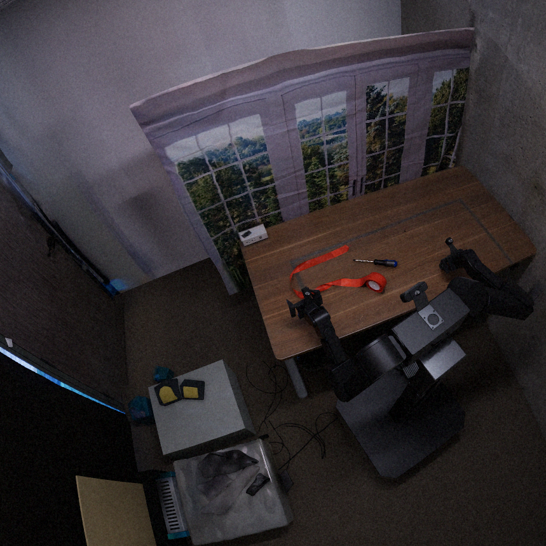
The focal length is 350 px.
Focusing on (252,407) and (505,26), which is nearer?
(505,26)

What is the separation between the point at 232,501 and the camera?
1.588 metres

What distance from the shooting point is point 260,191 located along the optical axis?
165.2 centimetres

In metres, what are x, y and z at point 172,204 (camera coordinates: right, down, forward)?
(-0.734, -0.507, 2.451)

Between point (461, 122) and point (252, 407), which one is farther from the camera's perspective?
point (252, 407)

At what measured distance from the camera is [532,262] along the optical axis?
1544mm

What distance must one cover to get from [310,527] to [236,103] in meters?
2.241

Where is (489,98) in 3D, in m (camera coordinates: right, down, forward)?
(1.141, -0.913, 1.426)

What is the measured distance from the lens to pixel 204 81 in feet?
3.678

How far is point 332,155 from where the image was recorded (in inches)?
62.76

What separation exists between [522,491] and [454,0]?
2861 millimetres

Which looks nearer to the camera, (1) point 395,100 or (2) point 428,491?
(1) point 395,100

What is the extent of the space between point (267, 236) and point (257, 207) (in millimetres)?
170

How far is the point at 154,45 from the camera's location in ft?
5.179

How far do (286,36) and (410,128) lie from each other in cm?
93.8

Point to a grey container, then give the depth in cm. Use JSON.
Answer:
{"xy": [228, 491], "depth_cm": 162.1}

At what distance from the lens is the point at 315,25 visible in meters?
1.756

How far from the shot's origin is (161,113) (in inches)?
46.00
